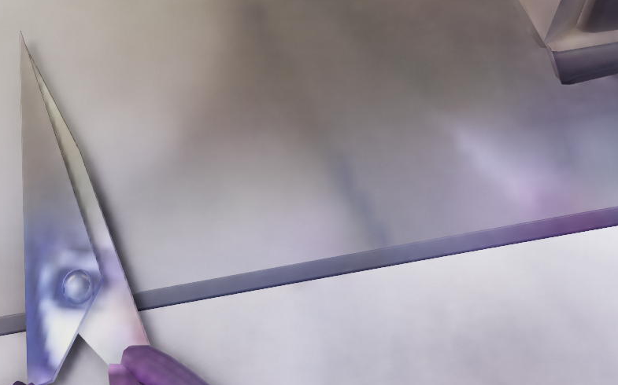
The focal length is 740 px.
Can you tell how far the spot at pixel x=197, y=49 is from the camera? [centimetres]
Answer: 19.9 centimetres.
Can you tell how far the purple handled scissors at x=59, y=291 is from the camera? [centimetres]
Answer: 17.4 centimetres.
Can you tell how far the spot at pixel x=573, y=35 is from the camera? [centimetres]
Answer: 15.1 centimetres.
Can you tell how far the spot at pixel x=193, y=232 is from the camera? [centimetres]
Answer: 18.3 centimetres.
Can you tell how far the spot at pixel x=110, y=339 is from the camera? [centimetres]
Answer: 17.2 centimetres.
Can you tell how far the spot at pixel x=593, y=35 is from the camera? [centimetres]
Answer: 15.0 centimetres.
